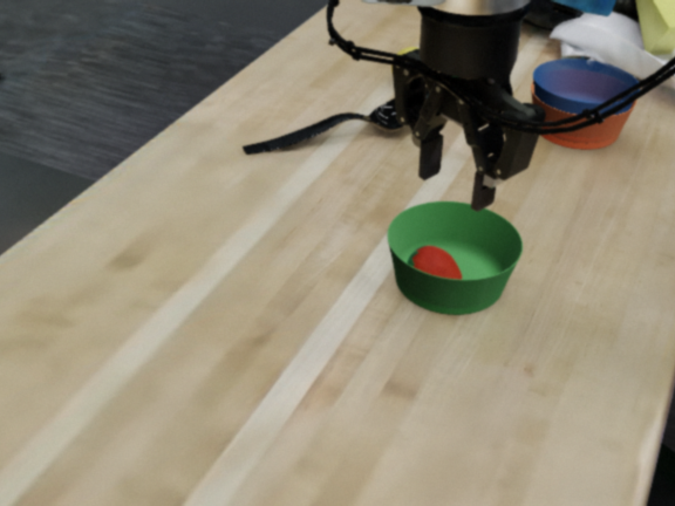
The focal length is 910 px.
Relative to the camera, the spot at (626, 124) sits at a depth of 1.094m.
The distance separating the green bowl located at (495, 237) and the black serving spoon located at (381, 116) is roughly 0.289m.
Between the black serving spoon located at (381, 116) and the green bowl located at (495, 237), the object deeper in the scene is the black serving spoon.
The spot at (668, 371) lies at roughly 0.756m from the camera.
In the depth comparison of the spot at (604, 273) and the spot at (322, 401), the closer one is the spot at (322, 401).
